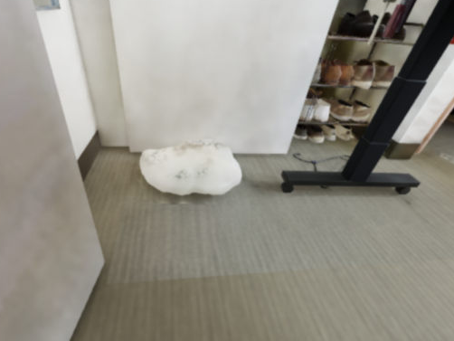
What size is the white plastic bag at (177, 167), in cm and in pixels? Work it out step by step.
Actual size: about 40.8 cm
Edge pixels: (141, 168), (239, 166)
Size in the image = sqrt((239 - 141)^2 + (168 - 166)^2) = 98 px
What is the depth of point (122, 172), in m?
0.977
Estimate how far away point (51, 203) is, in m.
0.368
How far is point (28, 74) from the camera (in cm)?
29.5
